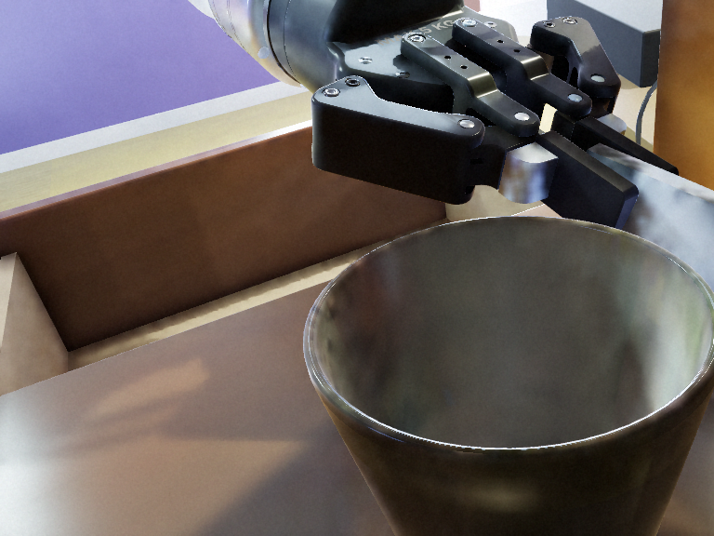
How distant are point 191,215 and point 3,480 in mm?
282

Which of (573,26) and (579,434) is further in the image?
(573,26)

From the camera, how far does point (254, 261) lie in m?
0.517

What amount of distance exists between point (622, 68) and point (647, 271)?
44.02 inches

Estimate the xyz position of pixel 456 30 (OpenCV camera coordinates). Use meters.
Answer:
(0.038, -0.091, 0.261)

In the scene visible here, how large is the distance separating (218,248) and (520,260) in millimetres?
372

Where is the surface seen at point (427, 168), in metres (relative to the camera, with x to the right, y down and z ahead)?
(0.023, -0.033, 0.223)

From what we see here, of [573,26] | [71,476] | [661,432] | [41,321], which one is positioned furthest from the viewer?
[41,321]

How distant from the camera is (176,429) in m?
0.228

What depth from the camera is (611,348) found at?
6.02 inches

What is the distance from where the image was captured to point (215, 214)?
489 millimetres

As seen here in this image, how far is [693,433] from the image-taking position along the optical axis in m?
0.111

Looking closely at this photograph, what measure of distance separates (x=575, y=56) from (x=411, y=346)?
0.154 meters

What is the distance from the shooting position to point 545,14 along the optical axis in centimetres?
155.3

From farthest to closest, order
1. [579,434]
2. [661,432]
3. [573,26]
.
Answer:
[573,26], [579,434], [661,432]

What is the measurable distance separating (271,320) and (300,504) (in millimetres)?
93

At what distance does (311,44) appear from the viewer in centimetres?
27.1

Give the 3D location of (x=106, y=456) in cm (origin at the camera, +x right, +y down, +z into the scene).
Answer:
(-8.2, 6.2, 22.2)

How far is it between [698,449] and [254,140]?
1.207 feet

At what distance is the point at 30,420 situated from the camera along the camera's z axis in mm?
245

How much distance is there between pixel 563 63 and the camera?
0.275 meters

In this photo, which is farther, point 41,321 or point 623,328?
point 41,321

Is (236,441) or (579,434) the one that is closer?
(579,434)
